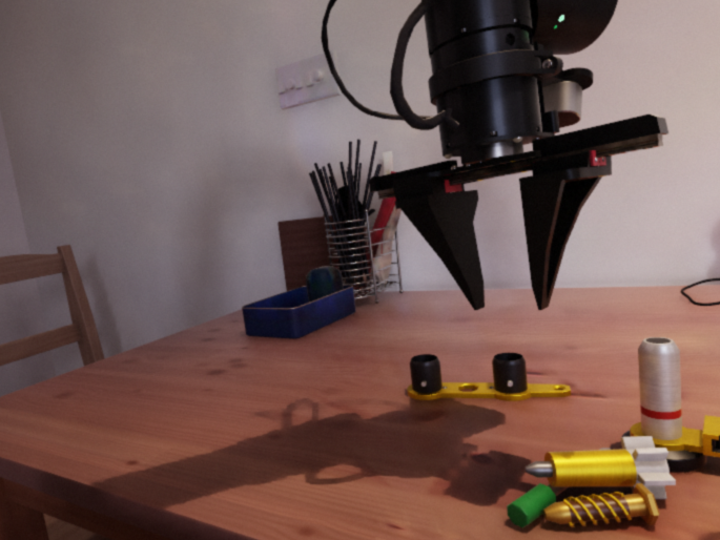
Find the distance between the yellow cylinder @ column 623, row 473 and the camera. Measure in centimetres. Answer: 31.2 cm.
How far does the screw @ column 613, row 504 lie from the point of view of this shot in centimetres? Answer: 29.5 cm.
depth of the chair @ column 88, row 341
Measure in centimetres. Answer: 126.4 cm.
What's the spatial distance between the point at column 656, row 518 and the chair @ column 88, row 341 in centimetres? Answer: 128.2 cm.
How far into the scene is the point at column 271, row 399, counting from the camera in centimetres? Answer: 53.2 cm.
